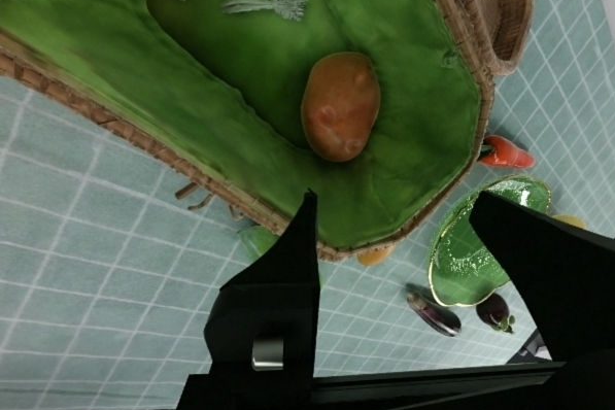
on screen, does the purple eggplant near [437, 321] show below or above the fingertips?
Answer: below
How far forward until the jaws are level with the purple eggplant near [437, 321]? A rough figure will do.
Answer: 0.12 m
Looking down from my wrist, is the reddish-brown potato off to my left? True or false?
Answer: true
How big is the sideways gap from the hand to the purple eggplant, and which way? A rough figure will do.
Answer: 0.16 m to the right
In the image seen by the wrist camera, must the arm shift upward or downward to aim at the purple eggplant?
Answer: down
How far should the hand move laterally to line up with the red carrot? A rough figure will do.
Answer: 0.20 m to the right
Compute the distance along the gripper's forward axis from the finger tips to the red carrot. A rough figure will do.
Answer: 0.16 m
